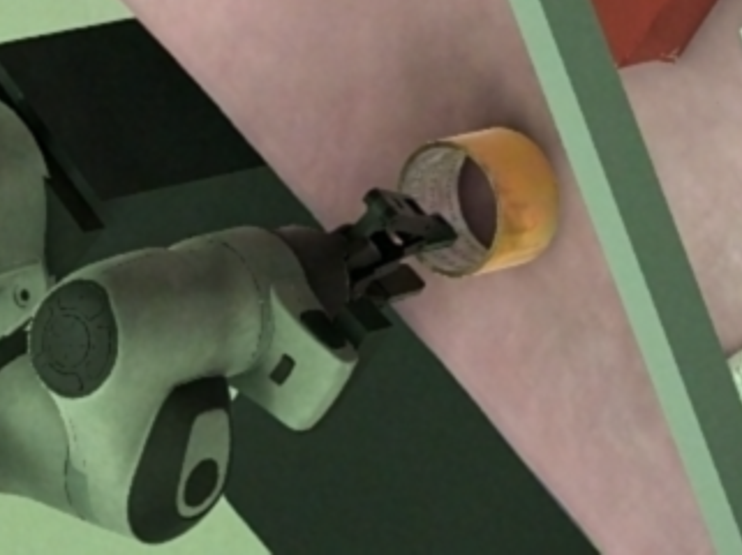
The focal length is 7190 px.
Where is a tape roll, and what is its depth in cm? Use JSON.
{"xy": [516, 223], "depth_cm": 453.4}
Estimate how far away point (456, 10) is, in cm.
460.1
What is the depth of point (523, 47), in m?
4.568
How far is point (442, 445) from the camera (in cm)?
539.0
